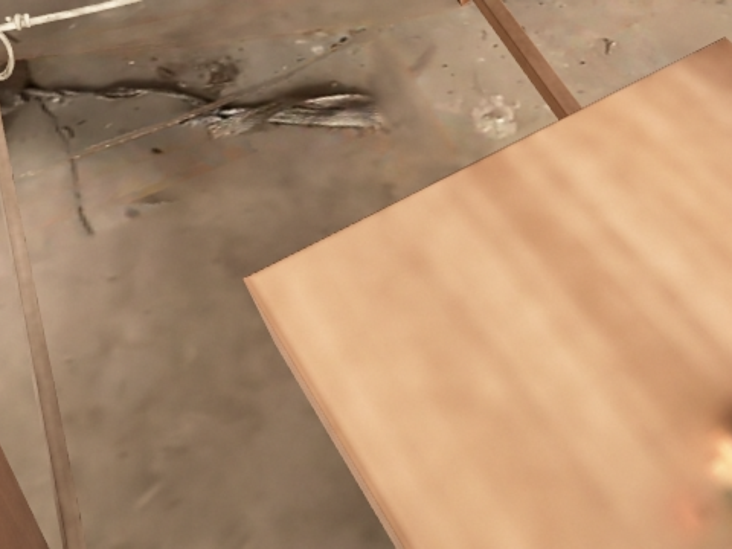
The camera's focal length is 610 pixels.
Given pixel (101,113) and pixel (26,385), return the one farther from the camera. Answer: Pixel (101,113).
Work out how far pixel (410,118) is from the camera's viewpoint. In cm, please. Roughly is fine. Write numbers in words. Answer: Seventy centimetres.
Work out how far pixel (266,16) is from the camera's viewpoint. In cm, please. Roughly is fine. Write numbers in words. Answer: Eighty centimetres.
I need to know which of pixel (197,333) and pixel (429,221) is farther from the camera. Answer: Pixel (197,333).
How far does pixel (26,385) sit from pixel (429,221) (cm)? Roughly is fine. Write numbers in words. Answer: Fifty-five centimetres.
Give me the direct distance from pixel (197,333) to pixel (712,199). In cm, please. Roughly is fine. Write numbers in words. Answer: Fifty-two centimetres.
